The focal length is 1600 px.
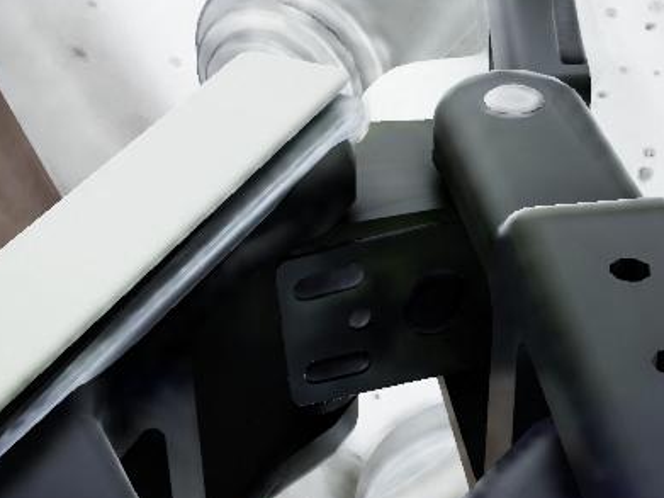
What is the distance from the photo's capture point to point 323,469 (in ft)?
1.483

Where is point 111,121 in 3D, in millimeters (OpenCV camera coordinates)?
(-56, -32, 401)

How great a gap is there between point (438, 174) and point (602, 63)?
0.699 ft

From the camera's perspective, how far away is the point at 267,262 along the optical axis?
0.113m

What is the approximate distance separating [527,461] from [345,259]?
2.9 cm

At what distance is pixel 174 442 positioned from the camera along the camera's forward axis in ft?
0.351

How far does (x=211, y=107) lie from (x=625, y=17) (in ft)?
0.737

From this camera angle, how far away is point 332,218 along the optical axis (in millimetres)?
116

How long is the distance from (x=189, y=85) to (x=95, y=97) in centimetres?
2.9

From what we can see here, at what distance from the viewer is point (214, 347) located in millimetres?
111

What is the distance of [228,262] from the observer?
0.356ft

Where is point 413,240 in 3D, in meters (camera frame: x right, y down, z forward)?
(0.006, -0.001, 0.120)

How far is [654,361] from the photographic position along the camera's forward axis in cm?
9.0

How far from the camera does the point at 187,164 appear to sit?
0.358ft

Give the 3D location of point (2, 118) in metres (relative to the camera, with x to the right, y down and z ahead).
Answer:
(-0.085, -0.034, 0.409)

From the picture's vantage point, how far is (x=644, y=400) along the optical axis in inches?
3.38
